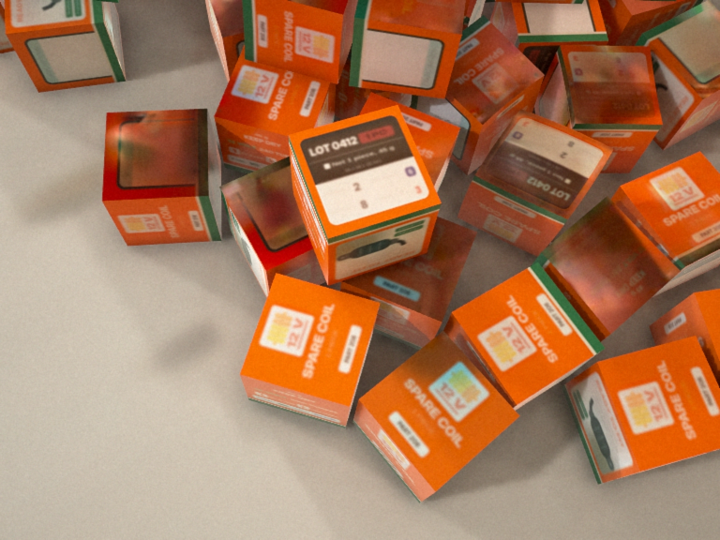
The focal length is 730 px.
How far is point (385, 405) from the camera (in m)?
0.303
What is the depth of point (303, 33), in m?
0.338
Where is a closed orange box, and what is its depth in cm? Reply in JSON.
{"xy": [408, 412], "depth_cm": 30.3}
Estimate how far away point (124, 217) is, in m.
0.347
